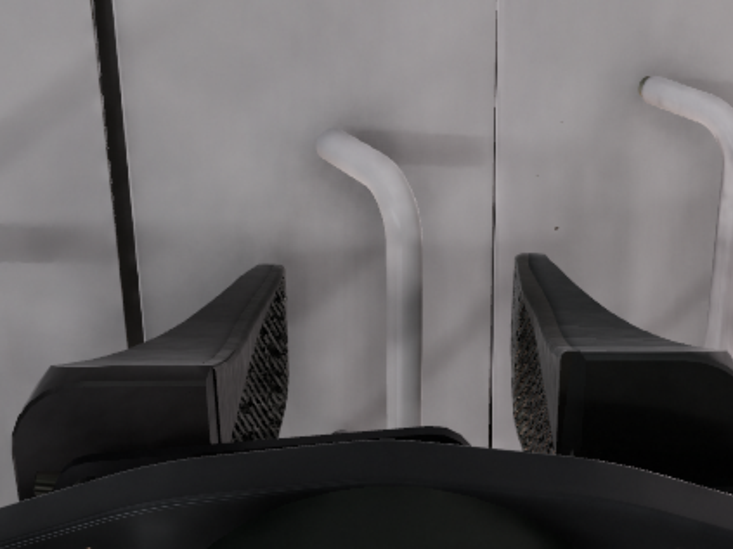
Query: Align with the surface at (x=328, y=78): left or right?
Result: Left!
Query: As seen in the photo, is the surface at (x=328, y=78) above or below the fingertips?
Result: Above
